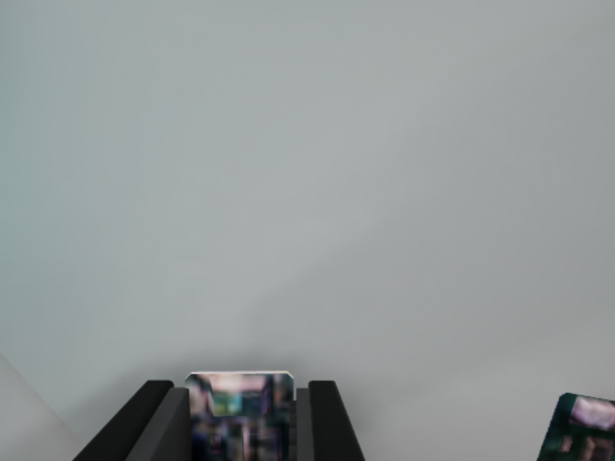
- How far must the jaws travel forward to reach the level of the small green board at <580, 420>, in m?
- 0.021m.
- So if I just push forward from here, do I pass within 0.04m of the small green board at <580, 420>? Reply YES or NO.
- NO.
